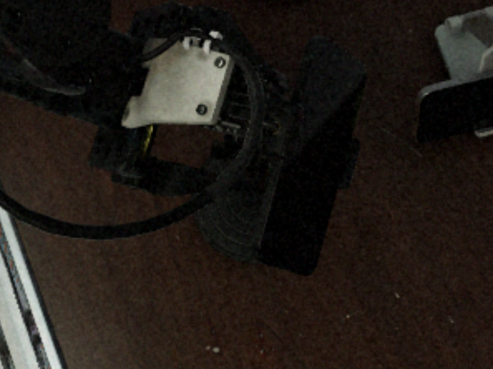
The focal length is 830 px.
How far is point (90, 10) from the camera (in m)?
0.384
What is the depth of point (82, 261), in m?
0.756
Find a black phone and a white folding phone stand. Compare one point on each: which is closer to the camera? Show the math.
Black phone: pixel (301, 191), depth ≈ 52.5 cm
White folding phone stand: pixel (468, 50), depth ≈ 76.3 cm
Compare the depths: 52.5 < 76.3
Closer to the camera: black phone
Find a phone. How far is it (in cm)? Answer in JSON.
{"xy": [452, 115], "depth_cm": 70.9}
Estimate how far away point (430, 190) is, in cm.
73.7
